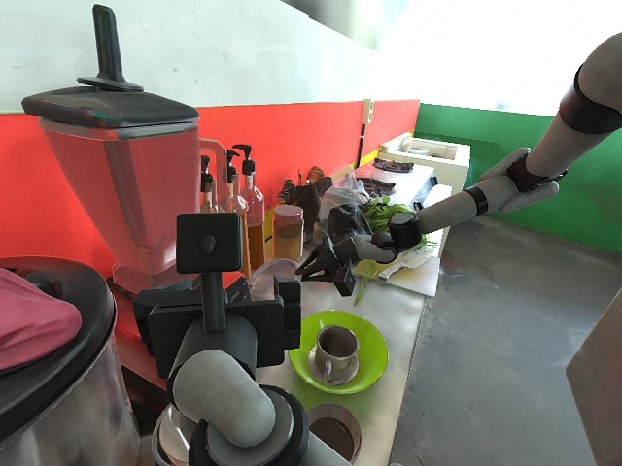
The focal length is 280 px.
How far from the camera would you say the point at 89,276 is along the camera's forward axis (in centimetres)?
30.6

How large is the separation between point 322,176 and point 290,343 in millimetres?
712

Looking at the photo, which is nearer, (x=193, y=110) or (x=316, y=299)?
(x=193, y=110)

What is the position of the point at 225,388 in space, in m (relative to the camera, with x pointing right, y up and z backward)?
(-0.043, -0.081, -0.150)

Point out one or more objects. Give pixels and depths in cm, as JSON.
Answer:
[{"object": "black jug lid", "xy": [148, 110], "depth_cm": 31.4}, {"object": "metallic container", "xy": [337, 361], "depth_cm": 47.5}, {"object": "blender tamper", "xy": [104, 33], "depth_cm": 30.8}, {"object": "white cutting board", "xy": [416, 280], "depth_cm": 76.4}]

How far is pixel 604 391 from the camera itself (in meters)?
0.29

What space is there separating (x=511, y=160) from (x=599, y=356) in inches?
15.44

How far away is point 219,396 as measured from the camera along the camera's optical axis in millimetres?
148

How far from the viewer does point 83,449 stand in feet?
0.88

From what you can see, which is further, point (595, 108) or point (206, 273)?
point (595, 108)

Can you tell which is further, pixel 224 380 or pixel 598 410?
pixel 598 410

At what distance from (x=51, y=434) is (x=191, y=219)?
205 millimetres

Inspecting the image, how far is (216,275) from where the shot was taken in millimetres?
202

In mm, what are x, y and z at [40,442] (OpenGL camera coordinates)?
(-200, -156, -226)

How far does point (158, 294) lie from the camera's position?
0.803ft

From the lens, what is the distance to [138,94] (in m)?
0.33

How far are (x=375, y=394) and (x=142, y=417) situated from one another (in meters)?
0.35

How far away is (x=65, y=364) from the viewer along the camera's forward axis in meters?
0.23
